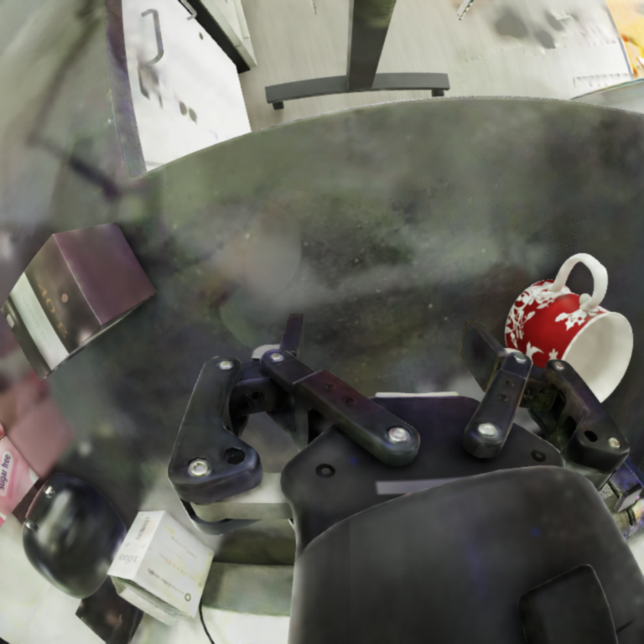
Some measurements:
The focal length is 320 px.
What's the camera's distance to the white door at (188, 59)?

It's about 43.2 centimetres away.

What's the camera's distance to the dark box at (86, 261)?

It's about 20.2 centimetres away.

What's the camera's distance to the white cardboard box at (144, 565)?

It's about 32.1 centimetres away.

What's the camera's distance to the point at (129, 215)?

It's about 25.1 centimetres away.

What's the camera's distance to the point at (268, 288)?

It's about 27.3 centimetres away.

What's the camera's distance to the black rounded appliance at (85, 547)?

It's about 32.8 centimetres away.

